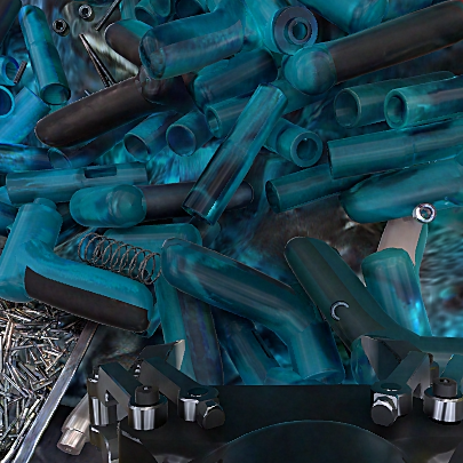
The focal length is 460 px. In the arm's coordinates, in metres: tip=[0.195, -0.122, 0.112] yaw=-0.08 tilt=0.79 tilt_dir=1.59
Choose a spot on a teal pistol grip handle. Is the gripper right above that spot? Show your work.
Teal pistol grip handle: at (26, 254)
Going straight down, the gripper lands at: (282, 400)
Error right in the picture ≈ -0.180 m
Error up in the picture ≈ 0.106 m
Picture right, in the arm's axes = (cos(yaw), sin(yaw)) = (cos(-0.08), sin(-0.08)) = (0.997, -0.080)
Picture up, in the arm's axes = (-sin(yaw), cos(yaw)) = (0.080, 0.997)
Move = error right × picture right + error up × picture up = -0.180 × (0.997, -0.080) + 0.106 × (0.080, 0.997) = (-0.171, 0.120) m
New position = tip + move = (0.195, -0.122) + (-0.171, 0.120) = (0.024, -0.002) m
Length of the move = √((-0.171)² + 0.120²) = 0.209 m
Lined up (within 0.02 m)? 0.209 ≥ 0.02, so no
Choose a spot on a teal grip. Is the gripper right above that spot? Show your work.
Teal grip: at (376, 192)
Going straight down, the gripper lands at: (282, 400)
Error right in the picture ≈ 0.086 m
Error up in the picture ≈ 0.148 m
Picture right, in the arm's axes = (cos(yaw), sin(yaw)) = (cos(-0.08), sin(-0.08)) = (0.997, -0.080)
Picture up, in the arm's axes = (-sin(yaw), cos(yaw)) = (0.080, 0.997)
Move = error right × picture right + error up × picture up = 0.086 × (0.997, -0.080) + 0.148 × (0.080, 0.997) = (0.098, 0.141) m
New position = tip + move = (0.195, -0.122) + (0.098, 0.141) = (0.293, 0.019) m
Length of the move = √(0.098² + 0.141²) = 0.172 m
Lined up (within 0.02 m)? 0.172 ≥ 0.02, so no
